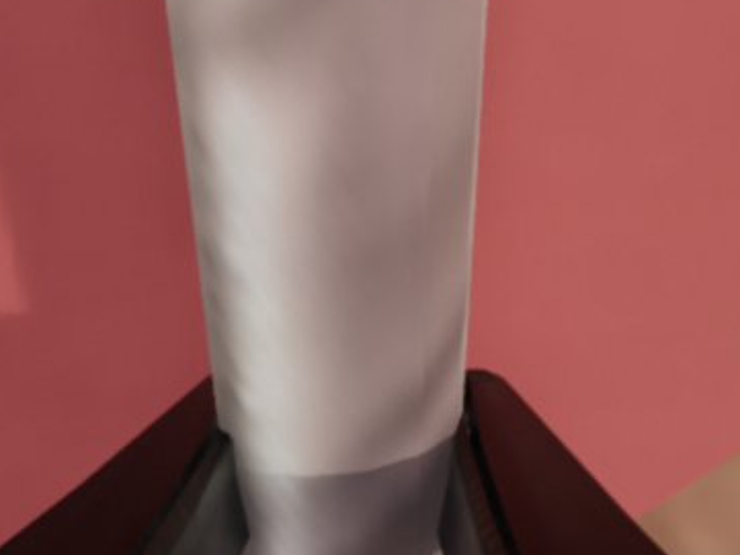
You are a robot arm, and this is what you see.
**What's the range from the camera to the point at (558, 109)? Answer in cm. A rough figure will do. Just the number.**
10

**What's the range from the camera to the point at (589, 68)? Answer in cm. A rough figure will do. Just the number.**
10

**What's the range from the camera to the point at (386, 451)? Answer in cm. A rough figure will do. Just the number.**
6

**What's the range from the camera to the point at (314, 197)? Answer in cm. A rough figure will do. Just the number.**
5

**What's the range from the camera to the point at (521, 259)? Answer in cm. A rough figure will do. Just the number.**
11

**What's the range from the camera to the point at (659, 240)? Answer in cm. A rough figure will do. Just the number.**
11

